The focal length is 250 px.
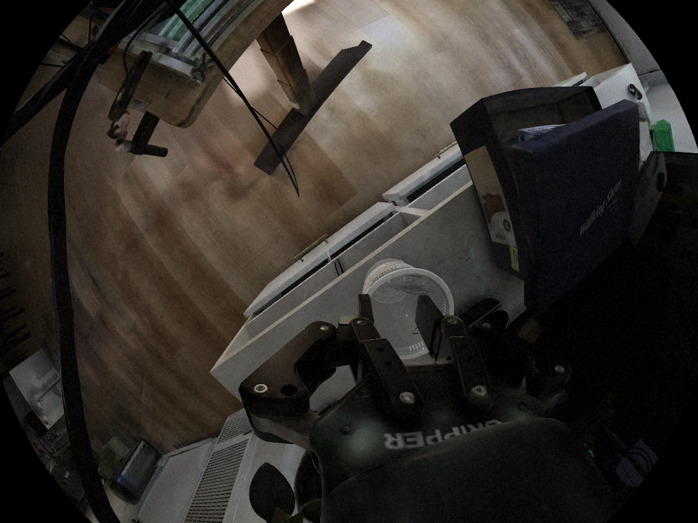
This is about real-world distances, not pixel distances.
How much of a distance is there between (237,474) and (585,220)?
1.184 m

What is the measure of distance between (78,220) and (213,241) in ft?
3.749

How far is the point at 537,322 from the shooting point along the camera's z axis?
36.0 cm

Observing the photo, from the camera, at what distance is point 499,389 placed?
74mm

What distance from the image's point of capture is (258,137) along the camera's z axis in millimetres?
903

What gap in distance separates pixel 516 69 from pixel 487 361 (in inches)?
57.98

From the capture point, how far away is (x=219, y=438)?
95.5 centimetres

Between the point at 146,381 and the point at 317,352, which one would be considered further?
the point at 146,381

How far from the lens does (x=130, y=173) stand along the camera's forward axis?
0.897m

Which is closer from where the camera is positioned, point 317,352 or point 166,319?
point 317,352

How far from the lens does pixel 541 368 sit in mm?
78

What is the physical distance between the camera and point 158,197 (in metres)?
0.938

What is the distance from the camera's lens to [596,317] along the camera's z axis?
0.264 metres

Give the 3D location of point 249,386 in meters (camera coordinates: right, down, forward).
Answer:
(-0.034, 0.043, 0.074)

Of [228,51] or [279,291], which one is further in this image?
[279,291]

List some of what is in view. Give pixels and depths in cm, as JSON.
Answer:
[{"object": "dark blue box", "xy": [576, 204], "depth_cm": 22.6}]

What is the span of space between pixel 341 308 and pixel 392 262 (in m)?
0.134

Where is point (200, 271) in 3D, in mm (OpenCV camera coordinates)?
(-688, 46, 1029)
